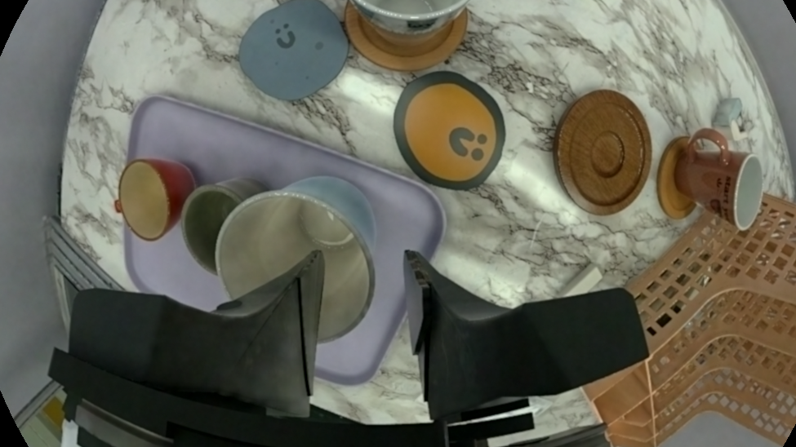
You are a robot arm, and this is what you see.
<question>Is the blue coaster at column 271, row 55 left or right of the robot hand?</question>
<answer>left</answer>
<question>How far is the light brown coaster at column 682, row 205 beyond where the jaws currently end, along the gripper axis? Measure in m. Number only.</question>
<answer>0.069</answer>
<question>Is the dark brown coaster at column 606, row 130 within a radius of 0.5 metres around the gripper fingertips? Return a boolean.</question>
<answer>True</answer>
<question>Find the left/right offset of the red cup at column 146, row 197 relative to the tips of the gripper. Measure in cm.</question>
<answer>20.7 to the left</answer>
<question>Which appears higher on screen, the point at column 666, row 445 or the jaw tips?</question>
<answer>The jaw tips</answer>
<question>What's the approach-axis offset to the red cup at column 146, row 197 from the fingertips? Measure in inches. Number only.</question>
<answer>2.9</answer>
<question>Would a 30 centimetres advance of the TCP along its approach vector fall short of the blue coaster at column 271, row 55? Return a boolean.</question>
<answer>False</answer>
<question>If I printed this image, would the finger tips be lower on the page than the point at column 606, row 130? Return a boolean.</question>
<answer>True</answer>
